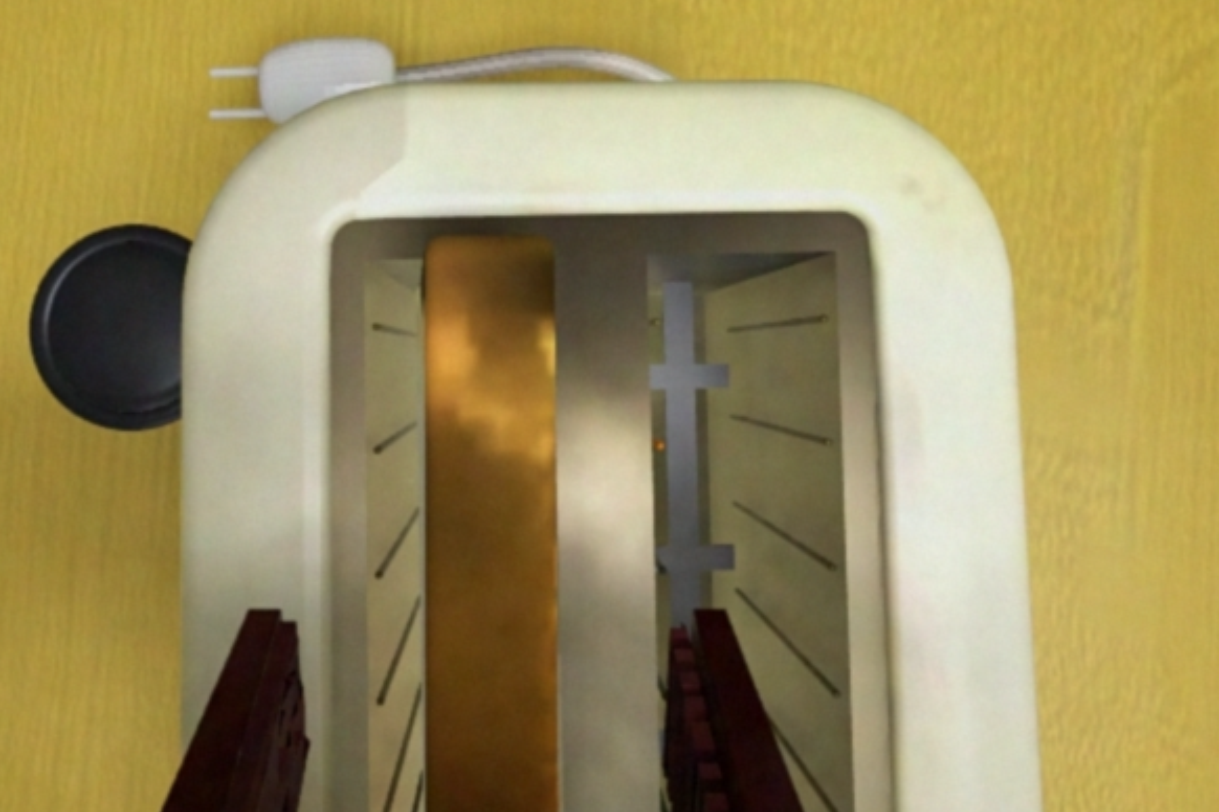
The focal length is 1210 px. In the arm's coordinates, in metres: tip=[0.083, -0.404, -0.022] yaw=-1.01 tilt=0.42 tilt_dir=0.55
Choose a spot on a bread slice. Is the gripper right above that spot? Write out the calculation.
Bread slice: at (476, 656)
Spot straight below the gripper: (487, 674)
Error right in the picture ~ -0.001 m
Error up in the picture ~ 0.002 m
Picture right, in the arm's axes = (cos(yaw), sin(yaw)) = (cos(-1.01), sin(-1.01)) = (0.532, -0.847)
Picture up, in the arm's axes = (-sin(yaw), cos(yaw)) = (0.847, 0.532)
Move = error right * picture right + error up * picture up = -0.001 * (0.532, -0.847) + 0.002 * (0.847, 0.532) = (0.001, 0.002) m
Target = tip + move = (0.083, -0.404) + (0.001, 0.002) = (0.084, -0.402) m
Distance to move = sqrt(0.001**2 + 0.002**2) = 0.002 m
Lined up (within 0.02 m)? 0.002 < 0.02, so yes
